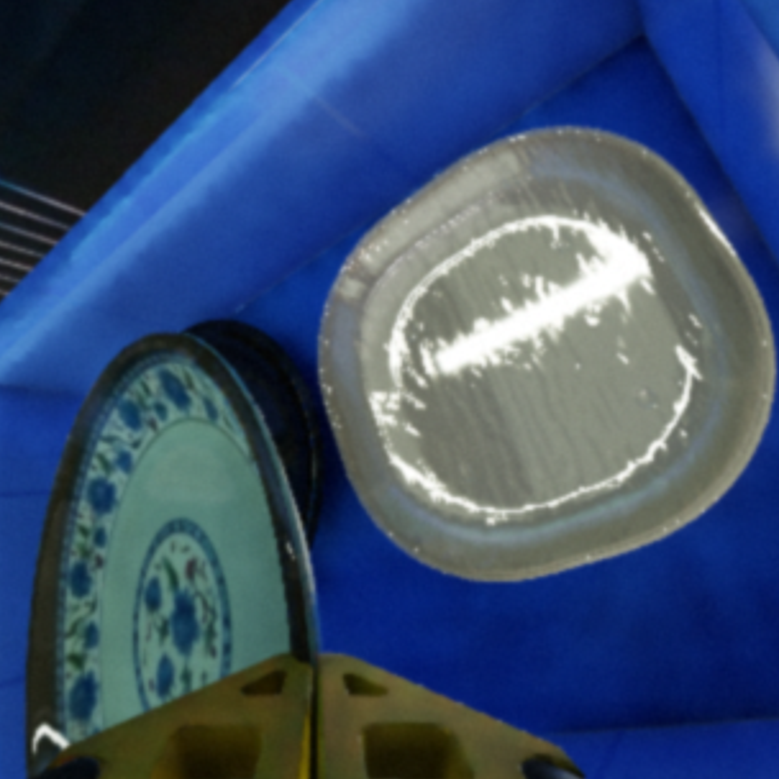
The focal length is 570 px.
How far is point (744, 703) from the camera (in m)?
0.16
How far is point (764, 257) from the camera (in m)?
0.17
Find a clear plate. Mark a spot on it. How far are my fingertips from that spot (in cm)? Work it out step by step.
Where the fingertips would meet: at (314, 680), depth ≈ 8.9 cm
Clear plate: at (536, 339), depth ≈ 20.1 cm
Ahead = object depth - fingertip depth = 20.1 - 8.9 = 11.2 cm
Right of the fingertips ≈ 7.5 cm
Down from the fingertips ≈ -6.3 cm
Total distance = √(ahead² + right² + down²) = √(11.2² + 7.5² + (-6.3)²) = 14.9 cm
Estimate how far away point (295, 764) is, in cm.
5.7
